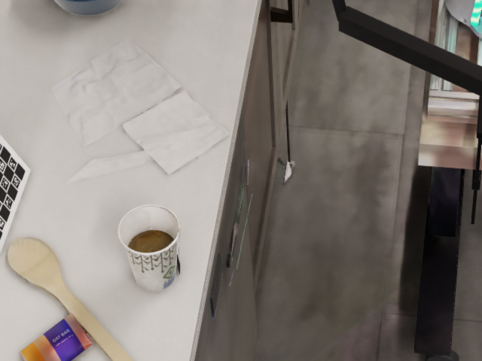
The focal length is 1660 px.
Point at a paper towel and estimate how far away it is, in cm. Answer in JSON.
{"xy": [114, 163], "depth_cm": 259.2}
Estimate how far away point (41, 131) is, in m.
2.644
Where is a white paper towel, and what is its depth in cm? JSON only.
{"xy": [162, 127], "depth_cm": 263.4}
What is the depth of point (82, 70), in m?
2.722
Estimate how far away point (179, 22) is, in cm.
278.2
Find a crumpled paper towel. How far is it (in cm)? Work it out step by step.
Position in the image: (126, 90)
Opposite edges: (66, 116), (156, 62)
Span in the image = √((156 − 66)² + (116 − 62)²) = 105 px
Actual span ≈ 17.7 cm
Distance from the camera = focal length × actual span / span in the image = 1660 × 17.7 / 105 = 279.8 cm
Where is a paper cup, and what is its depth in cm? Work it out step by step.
Position in the image: (159, 253)
Opposite edges: (149, 204), (149, 291)
Span in the image = 291 − 204 = 87 px
Actual span ≈ 13.2 cm
Distance from the camera = focal length × actual span / span in the image = 1660 × 13.2 / 87 = 251.9 cm
